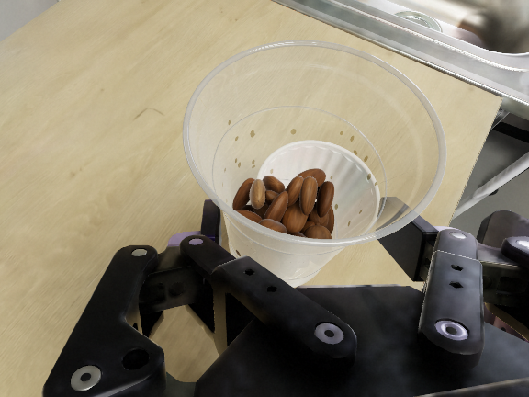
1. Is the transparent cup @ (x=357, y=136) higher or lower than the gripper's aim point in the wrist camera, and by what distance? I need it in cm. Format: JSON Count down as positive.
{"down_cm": -3.3}
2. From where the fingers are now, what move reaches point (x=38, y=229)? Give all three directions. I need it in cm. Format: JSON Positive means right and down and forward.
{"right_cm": -23.9, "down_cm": 10.4, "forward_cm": 18.5}
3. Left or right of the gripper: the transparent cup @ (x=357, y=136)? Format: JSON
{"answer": "right"}
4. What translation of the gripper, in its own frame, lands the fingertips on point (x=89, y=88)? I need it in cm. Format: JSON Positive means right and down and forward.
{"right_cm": -21.9, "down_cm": -3.0, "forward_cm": 34.3}
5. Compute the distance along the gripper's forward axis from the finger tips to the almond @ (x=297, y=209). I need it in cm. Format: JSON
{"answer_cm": 2.2}
